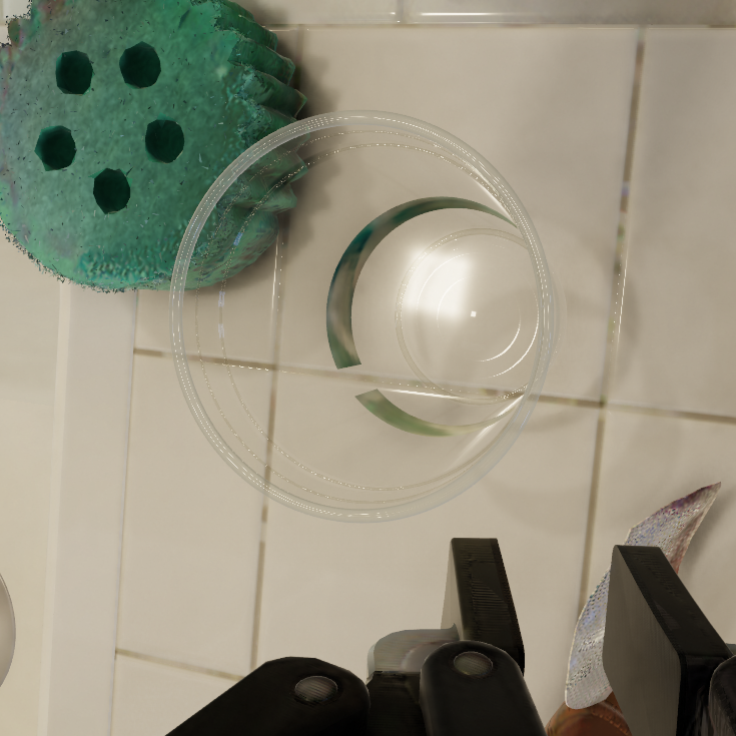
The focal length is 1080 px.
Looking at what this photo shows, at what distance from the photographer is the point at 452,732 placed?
0.355 feet

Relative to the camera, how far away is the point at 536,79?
332 mm

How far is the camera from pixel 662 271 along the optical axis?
321 millimetres

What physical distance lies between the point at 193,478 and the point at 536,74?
0.178 m

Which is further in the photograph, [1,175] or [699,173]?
[1,175]

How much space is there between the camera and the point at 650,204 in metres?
0.321

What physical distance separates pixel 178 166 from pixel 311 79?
0.194 ft

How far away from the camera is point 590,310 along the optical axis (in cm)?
32.9

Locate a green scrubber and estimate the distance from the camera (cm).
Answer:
[61, 156], 35.7 cm

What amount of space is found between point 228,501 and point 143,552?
0.040m

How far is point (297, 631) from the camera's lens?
0.369m

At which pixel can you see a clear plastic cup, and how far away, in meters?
(390, 395), 0.325 meters

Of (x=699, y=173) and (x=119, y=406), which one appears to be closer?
(x=699, y=173)

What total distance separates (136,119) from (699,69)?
169mm

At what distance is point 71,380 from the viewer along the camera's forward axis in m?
0.397

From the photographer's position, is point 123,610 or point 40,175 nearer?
point 40,175

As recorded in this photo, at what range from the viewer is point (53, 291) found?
57.6cm

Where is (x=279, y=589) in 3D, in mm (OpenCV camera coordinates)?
(-30, 76, 371)

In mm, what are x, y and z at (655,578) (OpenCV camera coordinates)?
(41, 30, 152)
